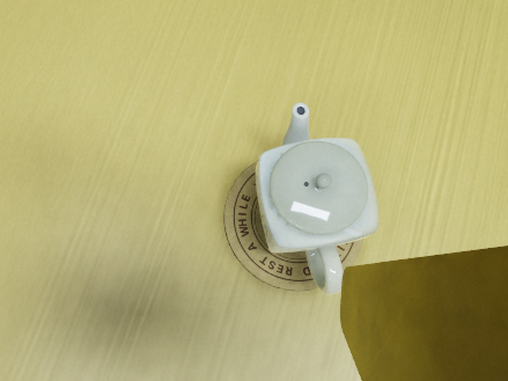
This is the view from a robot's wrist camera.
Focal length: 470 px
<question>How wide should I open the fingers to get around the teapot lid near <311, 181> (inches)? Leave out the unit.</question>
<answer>2.1</answer>
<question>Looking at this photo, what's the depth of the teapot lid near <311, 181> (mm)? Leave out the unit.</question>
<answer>250</answer>
